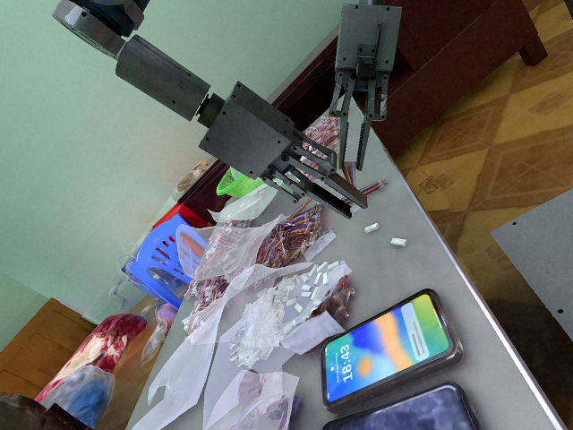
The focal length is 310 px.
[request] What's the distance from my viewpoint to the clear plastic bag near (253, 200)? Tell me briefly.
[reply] Roughly 31.5 inches from the viewpoint.
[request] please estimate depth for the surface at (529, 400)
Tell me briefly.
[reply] Depth: 8.2 inches.
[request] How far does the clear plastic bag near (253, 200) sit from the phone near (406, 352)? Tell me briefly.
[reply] It comes to 22.8 inches.
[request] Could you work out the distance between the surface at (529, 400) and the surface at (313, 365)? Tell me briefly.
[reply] Roughly 8.4 inches.
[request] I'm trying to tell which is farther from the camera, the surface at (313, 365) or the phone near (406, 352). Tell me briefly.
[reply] The surface at (313, 365).
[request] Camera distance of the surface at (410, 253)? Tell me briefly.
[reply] Around 14.7 inches.
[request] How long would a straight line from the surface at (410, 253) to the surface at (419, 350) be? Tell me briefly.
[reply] It comes to 5.0 inches.
